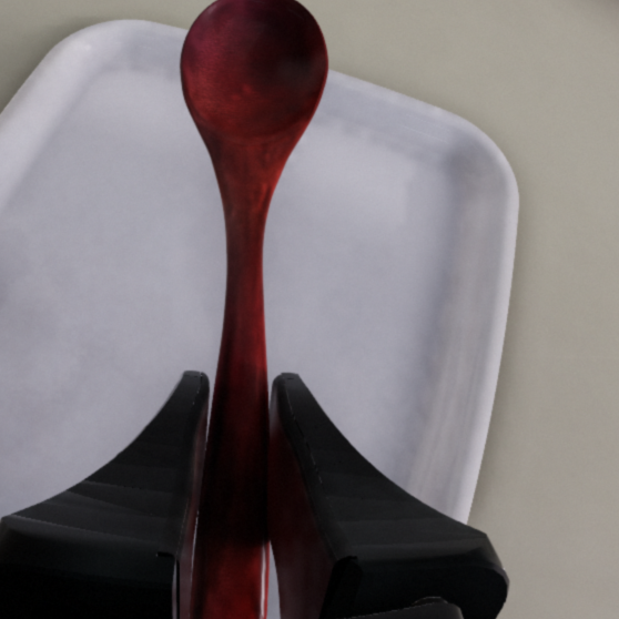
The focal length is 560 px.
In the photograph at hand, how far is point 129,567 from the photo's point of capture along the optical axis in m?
0.050

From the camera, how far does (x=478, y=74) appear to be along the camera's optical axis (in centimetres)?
24.6

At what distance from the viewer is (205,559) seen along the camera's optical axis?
105 millimetres

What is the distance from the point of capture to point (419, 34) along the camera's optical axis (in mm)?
250

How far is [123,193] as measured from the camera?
18.5 cm

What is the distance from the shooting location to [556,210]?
222mm

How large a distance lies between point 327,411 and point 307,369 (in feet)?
0.046

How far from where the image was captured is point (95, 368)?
160 mm

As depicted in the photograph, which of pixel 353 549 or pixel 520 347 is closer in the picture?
pixel 353 549

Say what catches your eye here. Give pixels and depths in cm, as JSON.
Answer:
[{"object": "reddish-brown wooden spoon", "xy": [251, 118], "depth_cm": 14.7}]

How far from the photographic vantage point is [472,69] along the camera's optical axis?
24.7 centimetres

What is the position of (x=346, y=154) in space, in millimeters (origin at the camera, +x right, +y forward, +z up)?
(15, 208, 58)

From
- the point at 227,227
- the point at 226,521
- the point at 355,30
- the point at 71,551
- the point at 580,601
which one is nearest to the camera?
the point at 71,551

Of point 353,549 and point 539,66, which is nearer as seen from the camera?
point 353,549

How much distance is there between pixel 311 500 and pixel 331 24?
23.1 cm

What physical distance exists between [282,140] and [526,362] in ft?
0.385

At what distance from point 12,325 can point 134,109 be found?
0.315 ft

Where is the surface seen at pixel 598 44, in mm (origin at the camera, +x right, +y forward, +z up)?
(179, 283, 153)
